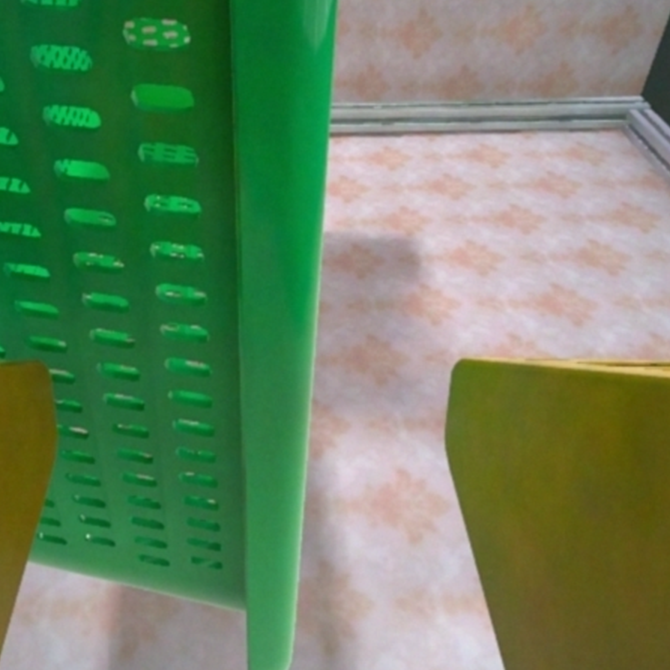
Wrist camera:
In the left-right direction, the spot at (155, 152) is displaced from the claw by 6 cm to the left.
Measured from the fingertips in the gripper frame, the spot at (310, 559) lies 4 cm to the right, 26 cm down and 29 cm forward.
Ignoring sideways offset, the spot at (155, 152) is ahead of the fingertips along the gripper's axis by 31 cm.
